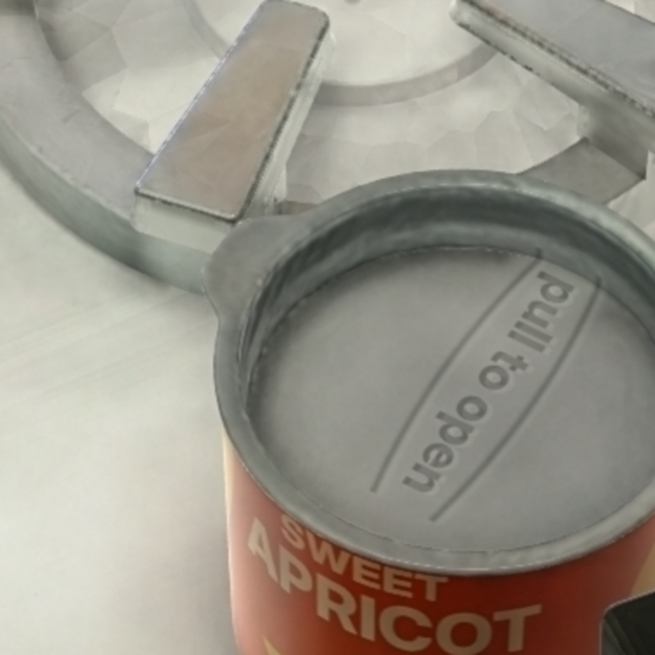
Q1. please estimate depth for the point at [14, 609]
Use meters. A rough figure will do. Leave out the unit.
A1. 0.48

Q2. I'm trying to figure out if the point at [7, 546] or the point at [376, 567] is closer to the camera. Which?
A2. point at [376, 567]

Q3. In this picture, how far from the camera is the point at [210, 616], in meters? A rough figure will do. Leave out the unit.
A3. 0.48

